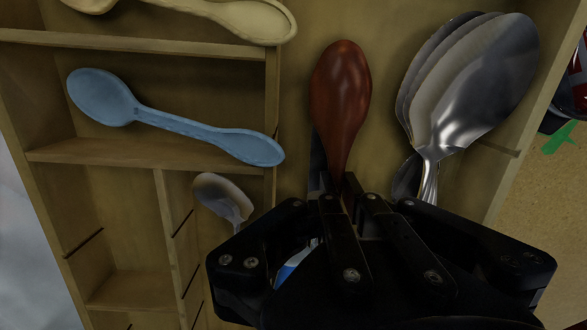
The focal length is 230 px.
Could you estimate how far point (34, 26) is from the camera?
5.29 inches

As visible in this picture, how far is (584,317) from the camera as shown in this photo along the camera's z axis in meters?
0.413

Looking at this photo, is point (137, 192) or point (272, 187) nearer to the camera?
point (272, 187)

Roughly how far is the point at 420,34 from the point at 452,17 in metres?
0.020

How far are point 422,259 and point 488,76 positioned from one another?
11.9 cm

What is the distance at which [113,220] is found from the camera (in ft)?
0.630

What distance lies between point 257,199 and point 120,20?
14.5 cm

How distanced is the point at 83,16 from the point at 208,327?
286 mm

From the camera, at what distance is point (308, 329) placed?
6.2 cm

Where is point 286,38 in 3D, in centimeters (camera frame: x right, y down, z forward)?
(-0.3, -5.8, 10.5)

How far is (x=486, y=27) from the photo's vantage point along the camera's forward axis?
109 millimetres

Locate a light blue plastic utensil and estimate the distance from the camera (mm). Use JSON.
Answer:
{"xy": [113, 97], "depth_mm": 148}

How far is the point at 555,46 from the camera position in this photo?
114mm

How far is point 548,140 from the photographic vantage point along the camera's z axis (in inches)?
11.46

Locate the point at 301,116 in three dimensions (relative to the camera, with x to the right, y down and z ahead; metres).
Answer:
(0.005, -0.034, 0.160)

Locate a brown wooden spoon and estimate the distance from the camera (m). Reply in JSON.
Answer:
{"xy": [339, 106], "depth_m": 0.144}

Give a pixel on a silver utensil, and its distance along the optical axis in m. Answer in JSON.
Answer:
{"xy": [230, 196], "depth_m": 0.162}

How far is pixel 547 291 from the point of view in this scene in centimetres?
38.9

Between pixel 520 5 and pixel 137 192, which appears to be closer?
pixel 520 5

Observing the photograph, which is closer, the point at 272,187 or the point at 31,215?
the point at 272,187
